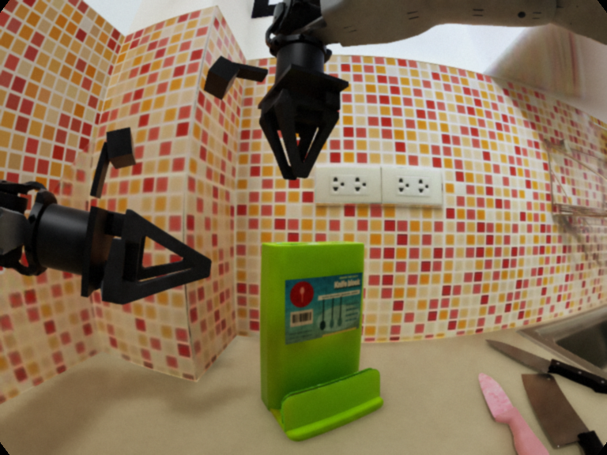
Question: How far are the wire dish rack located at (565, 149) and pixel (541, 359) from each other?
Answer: ~51.3 cm.

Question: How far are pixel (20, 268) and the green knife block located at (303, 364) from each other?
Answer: ~31.6 cm.

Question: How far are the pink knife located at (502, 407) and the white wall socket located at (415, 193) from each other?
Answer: ~37.4 cm.

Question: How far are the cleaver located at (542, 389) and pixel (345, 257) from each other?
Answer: ~35.4 cm.

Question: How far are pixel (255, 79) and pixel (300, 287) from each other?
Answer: ~23.0 cm.

